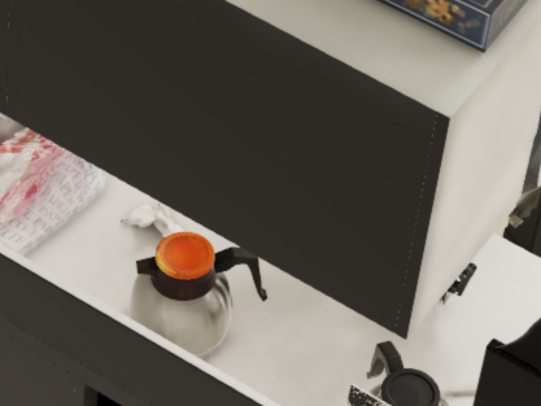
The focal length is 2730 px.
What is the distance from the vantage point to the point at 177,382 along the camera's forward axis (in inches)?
164.99

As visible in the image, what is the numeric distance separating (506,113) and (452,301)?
2.737 feet

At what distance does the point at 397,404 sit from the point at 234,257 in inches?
14.37

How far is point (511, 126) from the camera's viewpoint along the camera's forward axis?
3733 mm

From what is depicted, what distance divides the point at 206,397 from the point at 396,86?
862 mm

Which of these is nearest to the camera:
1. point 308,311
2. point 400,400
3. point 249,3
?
point 249,3

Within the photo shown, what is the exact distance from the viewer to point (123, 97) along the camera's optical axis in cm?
381.3

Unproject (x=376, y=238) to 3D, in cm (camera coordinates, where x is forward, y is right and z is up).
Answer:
(368.7, 14.3, -4.7)

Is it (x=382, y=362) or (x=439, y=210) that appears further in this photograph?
(x=382, y=362)

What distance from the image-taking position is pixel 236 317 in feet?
14.445

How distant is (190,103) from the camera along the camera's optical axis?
373.4 cm

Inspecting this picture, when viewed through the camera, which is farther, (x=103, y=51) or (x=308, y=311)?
(x=308, y=311)

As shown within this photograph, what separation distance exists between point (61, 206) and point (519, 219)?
2.750ft

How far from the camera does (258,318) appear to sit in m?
4.405

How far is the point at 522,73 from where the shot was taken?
364.8 cm

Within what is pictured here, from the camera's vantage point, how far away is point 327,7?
356.3 cm

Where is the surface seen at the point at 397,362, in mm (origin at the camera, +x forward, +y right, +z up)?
(4163, 193, -243)
